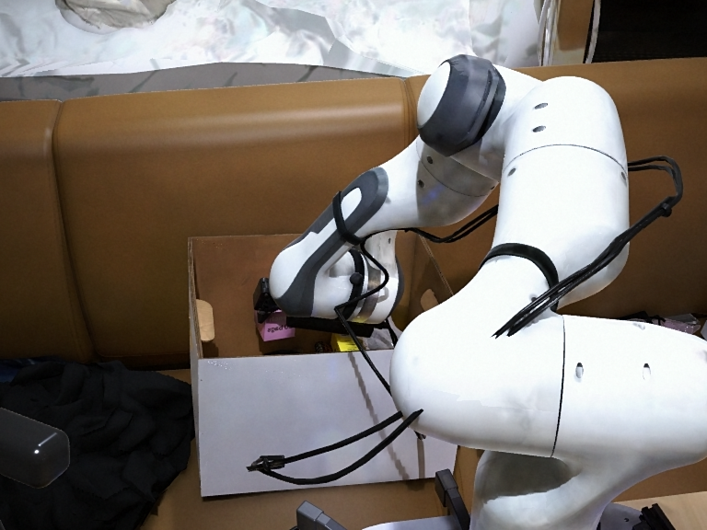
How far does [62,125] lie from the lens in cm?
149.5

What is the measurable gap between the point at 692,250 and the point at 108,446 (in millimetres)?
1042

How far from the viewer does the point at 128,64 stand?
200.8cm

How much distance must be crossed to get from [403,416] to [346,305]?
0.501 m

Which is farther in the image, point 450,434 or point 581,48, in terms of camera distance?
point 581,48

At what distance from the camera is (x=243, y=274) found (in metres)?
1.528

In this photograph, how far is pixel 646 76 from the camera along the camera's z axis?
1577 mm

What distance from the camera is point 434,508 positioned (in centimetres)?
140.1

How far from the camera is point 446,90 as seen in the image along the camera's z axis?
878mm

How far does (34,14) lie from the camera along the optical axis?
2218 mm

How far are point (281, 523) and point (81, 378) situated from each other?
1.233ft

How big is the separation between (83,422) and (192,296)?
246 mm

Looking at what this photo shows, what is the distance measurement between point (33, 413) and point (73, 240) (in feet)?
1.048

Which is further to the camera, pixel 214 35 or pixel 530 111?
pixel 214 35

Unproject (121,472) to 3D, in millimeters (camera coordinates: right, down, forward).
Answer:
(-338, 302, 1336)

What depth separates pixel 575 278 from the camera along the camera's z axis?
26.89 inches

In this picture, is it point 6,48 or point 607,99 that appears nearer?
point 607,99

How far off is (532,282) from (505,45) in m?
1.344

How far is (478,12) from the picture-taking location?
2.044 meters

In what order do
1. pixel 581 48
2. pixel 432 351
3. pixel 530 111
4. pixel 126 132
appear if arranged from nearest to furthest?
pixel 432 351
pixel 530 111
pixel 126 132
pixel 581 48

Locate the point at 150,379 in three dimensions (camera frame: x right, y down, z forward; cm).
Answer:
(-30.8, 17.4, 139.4)

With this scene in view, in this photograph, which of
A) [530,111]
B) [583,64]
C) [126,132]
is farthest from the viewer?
[583,64]

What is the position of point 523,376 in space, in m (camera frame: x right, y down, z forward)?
(0.122, 0.080, 0.659)
